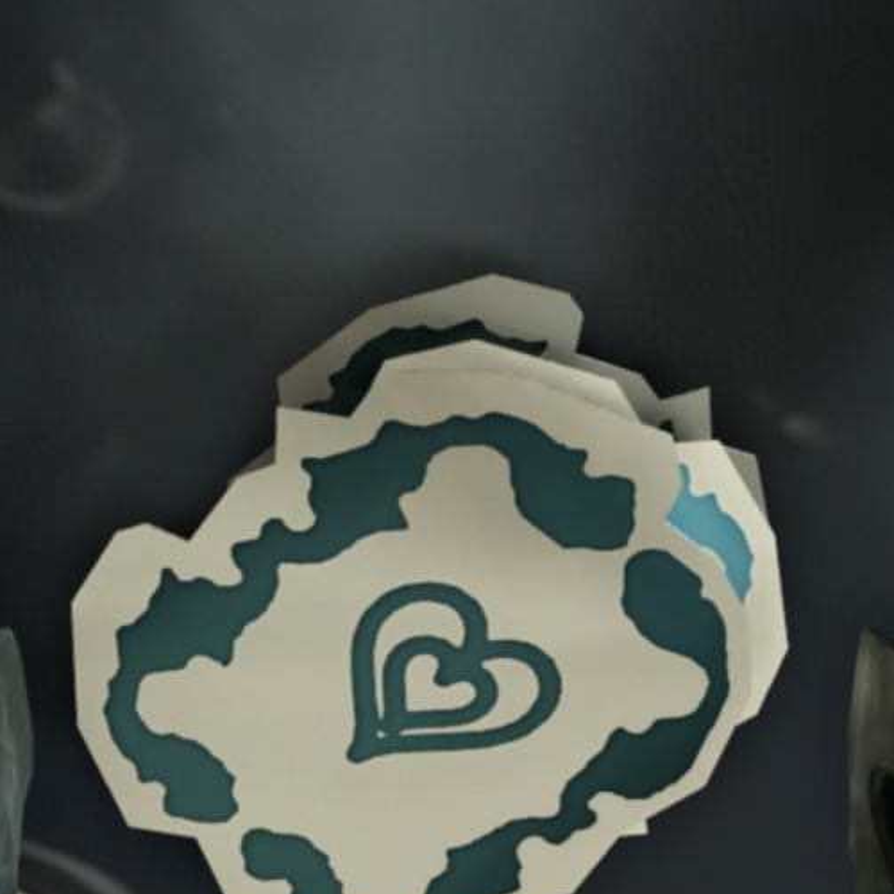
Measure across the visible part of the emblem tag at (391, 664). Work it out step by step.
Physical size ≈ 6.3 cm
Opposite edges: (107, 785), (690, 538)
Apparent size = √((690 - 107)² + (785 - 538)²) = 633 px
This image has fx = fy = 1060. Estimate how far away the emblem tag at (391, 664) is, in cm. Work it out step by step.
Depth = focal length · physical size / apparent size = 1060 · 6.3 / 633 = 10.5 cm
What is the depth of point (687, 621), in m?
0.102
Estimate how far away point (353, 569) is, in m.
0.100
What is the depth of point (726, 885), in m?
0.120
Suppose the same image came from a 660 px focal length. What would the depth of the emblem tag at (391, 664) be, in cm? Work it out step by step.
Depth = focal length · physical size / apparent size = 660 · 6.3 / 633 = 6.6 cm
